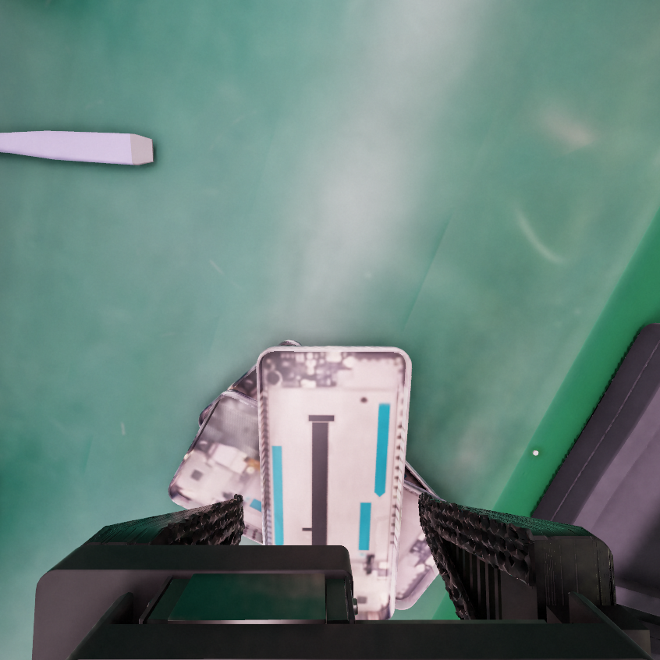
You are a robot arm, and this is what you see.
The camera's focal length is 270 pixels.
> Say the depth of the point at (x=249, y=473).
roughly 15.3 cm
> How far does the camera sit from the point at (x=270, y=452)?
roughly 14.3 cm
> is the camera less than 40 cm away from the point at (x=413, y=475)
yes
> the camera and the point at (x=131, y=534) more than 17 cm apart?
no
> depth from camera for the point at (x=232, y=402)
roughly 14.6 cm
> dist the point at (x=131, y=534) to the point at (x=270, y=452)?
roughly 7.8 cm
